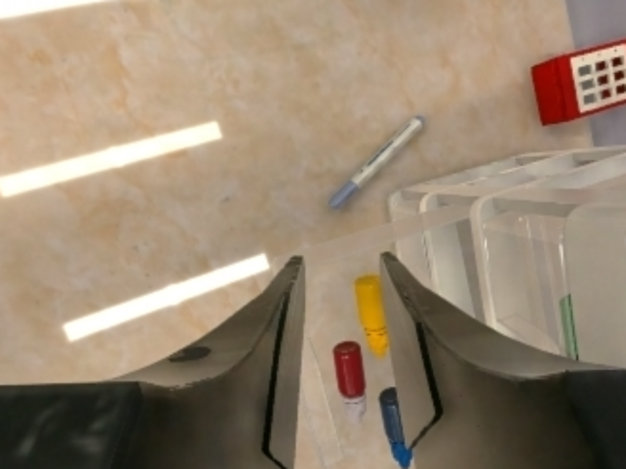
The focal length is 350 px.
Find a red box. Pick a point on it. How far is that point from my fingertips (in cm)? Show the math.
Where the fingertips would meet: at (341, 249), depth ≈ 13.9 cm
Red box: at (565, 92), depth ≈ 34.9 cm
Ahead = object depth - fingertip depth = 34.9 - 13.9 = 21.0 cm
Right of the fingertips ≈ 22.3 cm
Down from the fingertips ≈ -12.7 cm
Total distance = √(ahead² + right² + down²) = √(21.0² + 22.3² + (-12.7)²) = 33.2 cm
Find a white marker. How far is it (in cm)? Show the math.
Location: (371, 170)
Opposite edges: (355, 183), (422, 116)
Size in the image = √((422 - 355)² + (183 - 116)²) = 95 px
True size ≈ 9.3 cm
Distance = focal length × true size / size in the image = 350 × 9.3 / 95 = 34.3 cm
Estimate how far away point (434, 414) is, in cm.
7.1
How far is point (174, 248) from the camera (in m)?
0.299
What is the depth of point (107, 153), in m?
0.282
